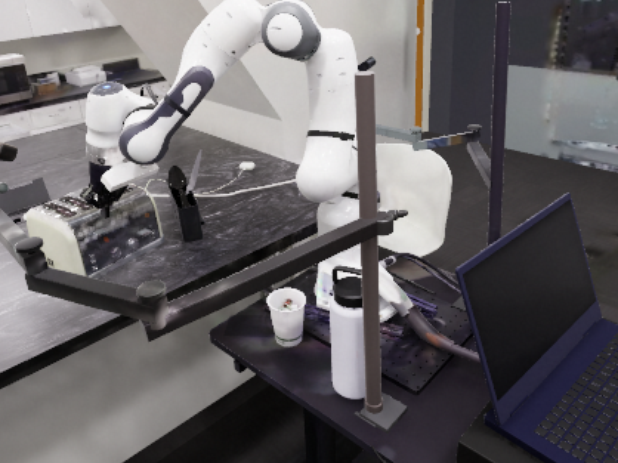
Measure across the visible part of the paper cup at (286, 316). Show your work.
Real span ≈ 12.8 cm
Edge pixels: (286, 288), (286, 345)
Span in the image = 345 − 288 = 57 px
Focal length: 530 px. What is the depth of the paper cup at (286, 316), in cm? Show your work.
Depth = focal length × real span ÷ span in the image = 530 × 12.8 ÷ 57 = 119.0 cm
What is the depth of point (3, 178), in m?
2.156
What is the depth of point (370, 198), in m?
0.861
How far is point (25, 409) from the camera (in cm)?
169.9
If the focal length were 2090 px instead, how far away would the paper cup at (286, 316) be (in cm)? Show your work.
Depth = focal length × real span ÷ span in the image = 2090 × 12.8 ÷ 57 = 469.3 cm
